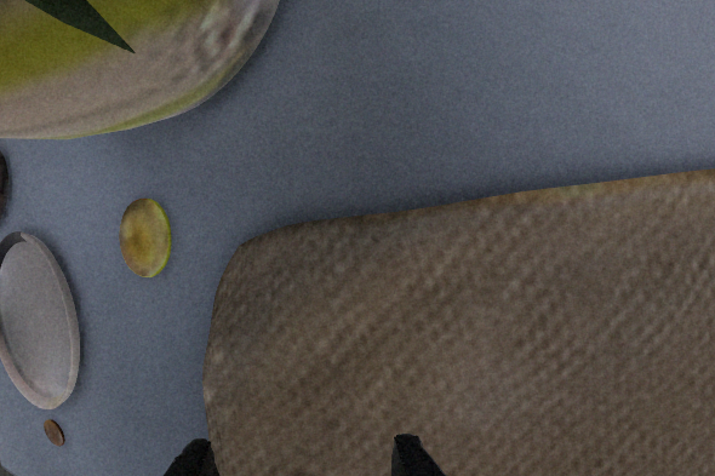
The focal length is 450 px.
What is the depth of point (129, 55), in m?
0.129
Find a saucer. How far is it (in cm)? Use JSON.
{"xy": [15, 313], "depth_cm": 31.8}
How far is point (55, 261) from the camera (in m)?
0.283
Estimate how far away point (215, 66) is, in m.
0.172
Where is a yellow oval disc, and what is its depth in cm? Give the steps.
Pixel: (147, 218)
Endpoints: (145, 198), (145, 277)
Span in pixels = 277 - 198 = 79 px
Physical span ≈ 4.5 cm
Distance = focal length × physical span / span in pixels = 450 × 4.5 / 79 = 25.6 cm
